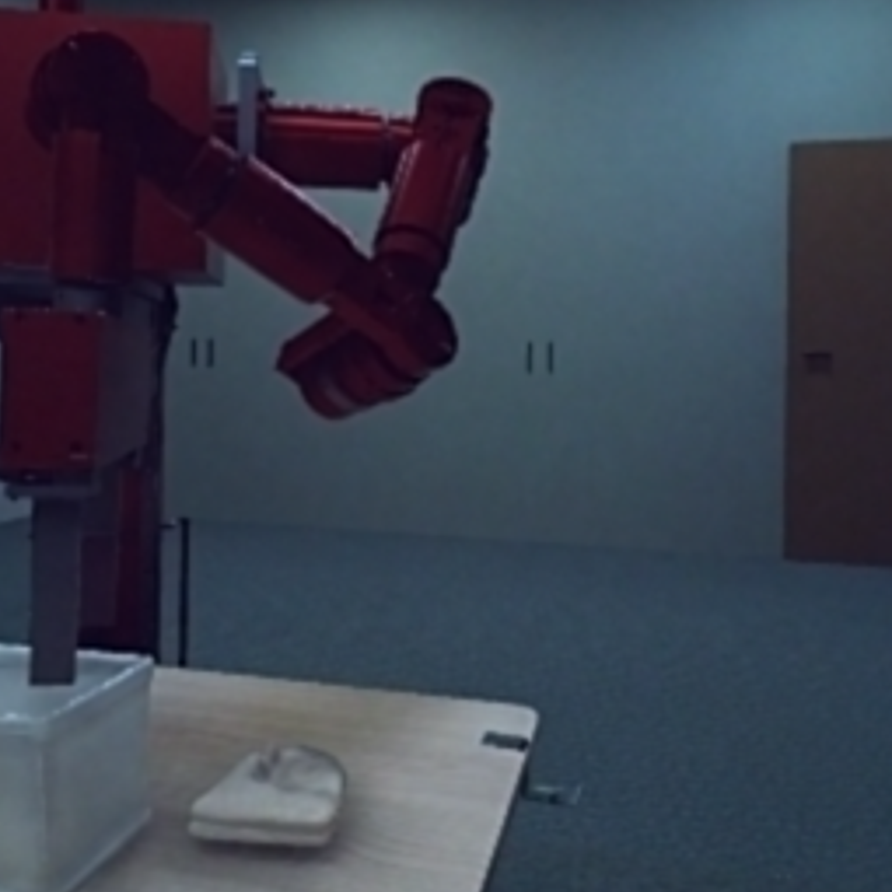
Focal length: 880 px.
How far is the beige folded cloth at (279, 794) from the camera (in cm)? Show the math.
Physical size ≈ 7.9 cm
Edges: (213, 790), (342, 798)
Size in pixels = √((342 - 213)² + (798 - 790)²) = 129 px
Depth = focal length · physical size / size in pixels = 880 · 7.9 / 129 = 53.9 cm
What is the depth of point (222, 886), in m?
0.488
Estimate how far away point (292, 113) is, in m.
0.858
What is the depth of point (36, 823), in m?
0.462
